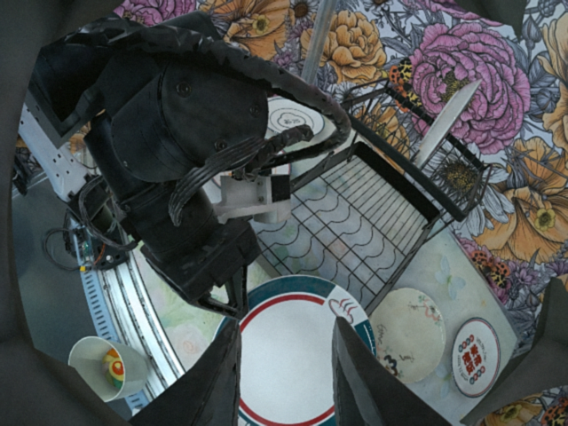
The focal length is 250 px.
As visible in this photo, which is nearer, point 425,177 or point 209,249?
point 209,249

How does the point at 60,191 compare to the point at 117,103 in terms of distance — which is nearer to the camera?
the point at 117,103

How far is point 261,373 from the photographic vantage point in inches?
8.81

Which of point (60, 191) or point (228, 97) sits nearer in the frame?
point (228, 97)

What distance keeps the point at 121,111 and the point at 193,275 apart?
9.9 centimetres

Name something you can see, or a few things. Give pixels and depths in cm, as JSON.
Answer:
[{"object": "black wire dish rack", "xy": [373, 161], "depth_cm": 62.2}, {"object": "pale green container", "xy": [86, 366], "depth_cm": 25.0}, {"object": "white plate", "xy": [445, 125], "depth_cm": 26.4}]

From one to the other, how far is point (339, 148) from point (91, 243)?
66.6cm

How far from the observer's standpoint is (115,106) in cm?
9.1

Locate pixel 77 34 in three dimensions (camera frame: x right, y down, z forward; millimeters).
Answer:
(-61, -53, 42)

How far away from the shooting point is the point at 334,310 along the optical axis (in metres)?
0.279

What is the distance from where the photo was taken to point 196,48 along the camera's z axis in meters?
0.065

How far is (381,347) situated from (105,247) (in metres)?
0.567

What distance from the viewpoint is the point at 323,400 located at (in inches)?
9.05

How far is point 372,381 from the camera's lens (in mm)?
54

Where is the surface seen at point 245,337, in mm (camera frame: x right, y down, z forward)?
(-39, 127, 232)

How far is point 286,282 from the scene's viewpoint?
0.260m

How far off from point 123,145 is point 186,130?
40mm

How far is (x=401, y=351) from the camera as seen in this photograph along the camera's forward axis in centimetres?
40.2
